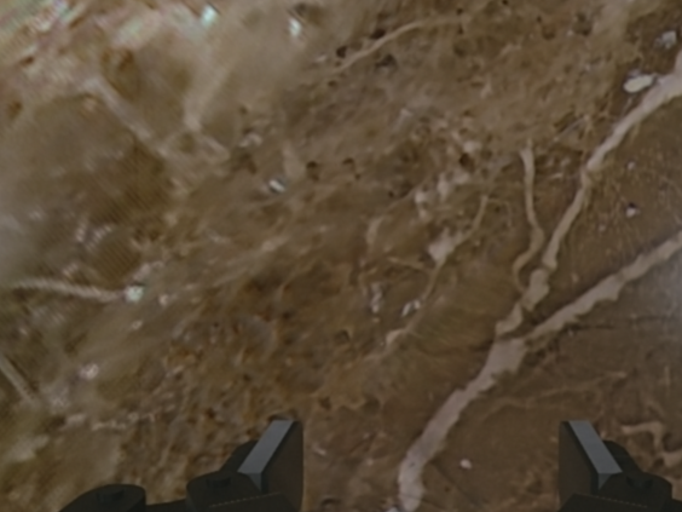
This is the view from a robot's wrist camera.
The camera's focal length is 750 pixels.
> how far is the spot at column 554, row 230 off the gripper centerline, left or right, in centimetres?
right by 3.9 cm
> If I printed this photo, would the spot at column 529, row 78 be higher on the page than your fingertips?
yes
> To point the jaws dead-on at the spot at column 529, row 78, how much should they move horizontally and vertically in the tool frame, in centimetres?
right by 3.0 cm; up by 10.2 cm
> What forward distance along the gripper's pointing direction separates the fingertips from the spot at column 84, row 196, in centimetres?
5.3 cm
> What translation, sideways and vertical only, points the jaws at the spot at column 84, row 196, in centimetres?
left by 11.0 cm; up by 6.5 cm
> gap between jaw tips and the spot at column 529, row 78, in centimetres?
11.9 cm
